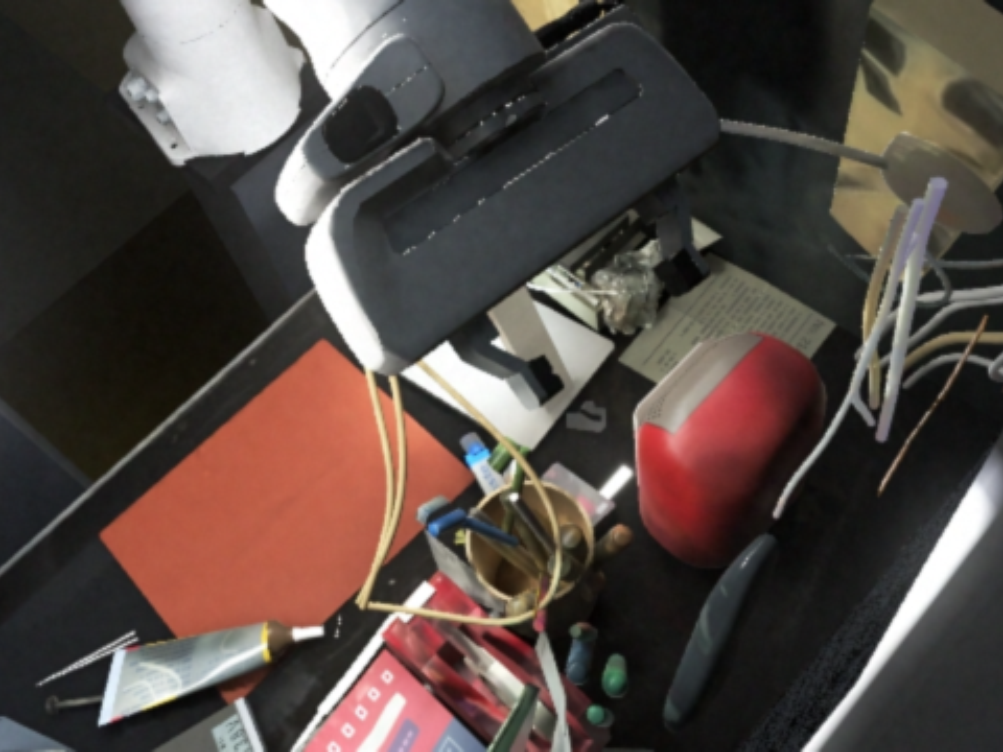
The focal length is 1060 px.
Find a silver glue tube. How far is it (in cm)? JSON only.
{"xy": [262, 642], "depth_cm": 80.5}
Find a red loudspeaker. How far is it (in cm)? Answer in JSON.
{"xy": [709, 441], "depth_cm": 66.5}
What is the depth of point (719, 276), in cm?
93.0
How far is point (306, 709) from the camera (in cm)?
80.5
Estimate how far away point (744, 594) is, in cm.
59.5
